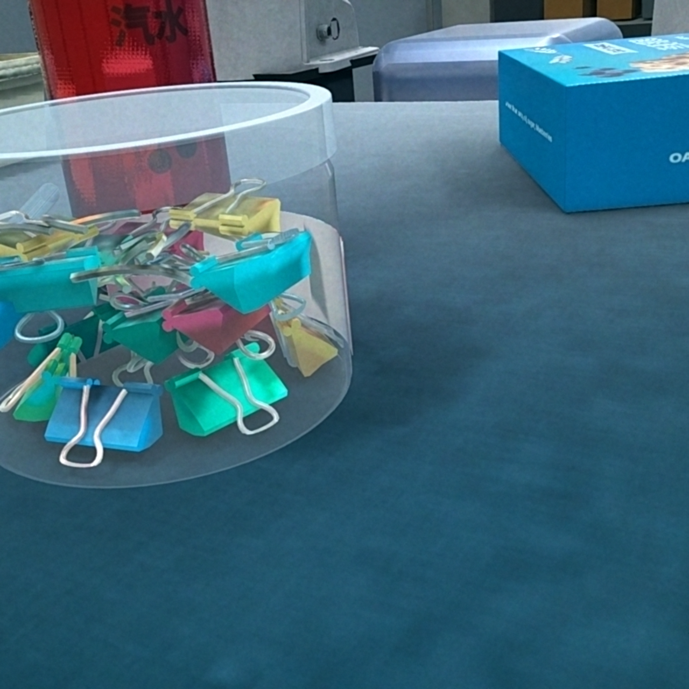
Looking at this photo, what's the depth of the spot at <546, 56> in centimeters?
43.4cm
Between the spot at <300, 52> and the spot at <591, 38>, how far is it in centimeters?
28.9cm
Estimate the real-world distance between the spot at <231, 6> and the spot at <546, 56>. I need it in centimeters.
54.5cm
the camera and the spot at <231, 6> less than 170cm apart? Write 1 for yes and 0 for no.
1
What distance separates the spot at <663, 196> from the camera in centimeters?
35.5cm
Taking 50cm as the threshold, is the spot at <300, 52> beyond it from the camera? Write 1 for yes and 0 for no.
1
